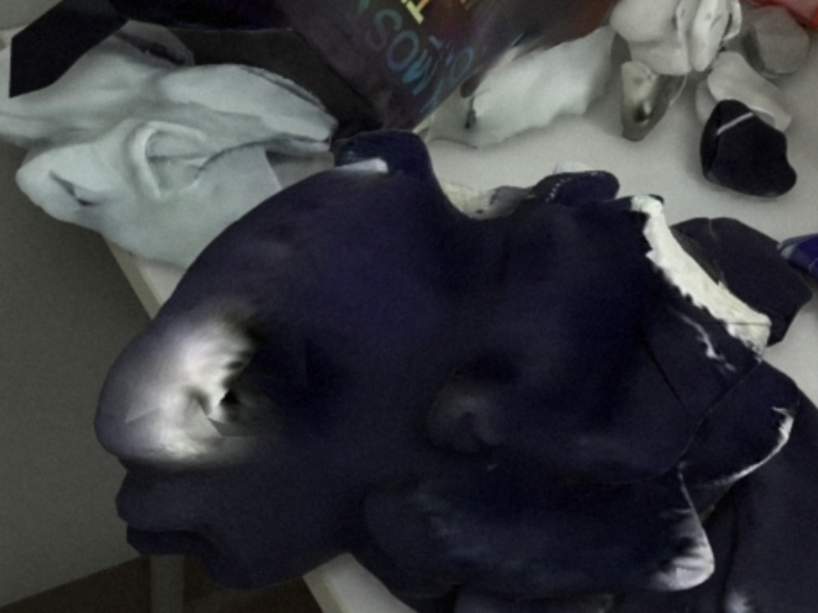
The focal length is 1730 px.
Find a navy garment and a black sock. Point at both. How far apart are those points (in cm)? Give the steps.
Navy garment: pixel (409, 315), depth ≈ 106.8 cm
Black sock: pixel (758, 165), depth ≈ 135.2 cm
Gap across the image ≈ 29.1 cm
Depth gap = 135.2 − 106.8 = 28.4 cm
Straight-line distance = √(gap across the image² + depth gap²) = √(29.1² + 28.4²) = 40.7 cm
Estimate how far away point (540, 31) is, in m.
1.292
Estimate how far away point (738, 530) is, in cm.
109.4
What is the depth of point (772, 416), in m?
1.126
